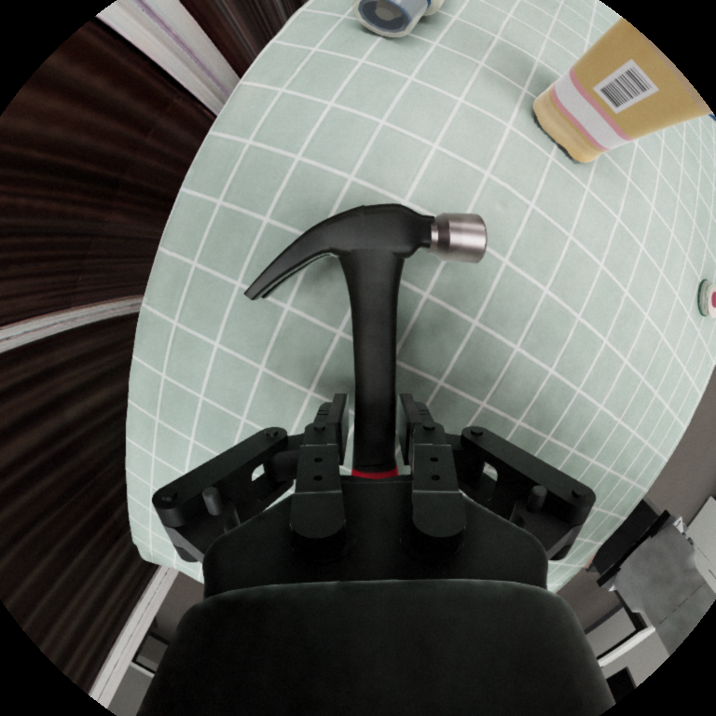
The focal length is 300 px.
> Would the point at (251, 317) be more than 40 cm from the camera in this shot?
no
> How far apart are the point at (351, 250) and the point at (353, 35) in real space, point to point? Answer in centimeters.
approximately 19.5 cm
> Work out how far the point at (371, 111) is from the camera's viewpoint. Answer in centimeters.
approximately 14.9 cm
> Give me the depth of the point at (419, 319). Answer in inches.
approximately 7.3 in
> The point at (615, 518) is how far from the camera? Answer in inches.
approximately 9.4 in
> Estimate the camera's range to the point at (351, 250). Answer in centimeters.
approximately 12.0 cm
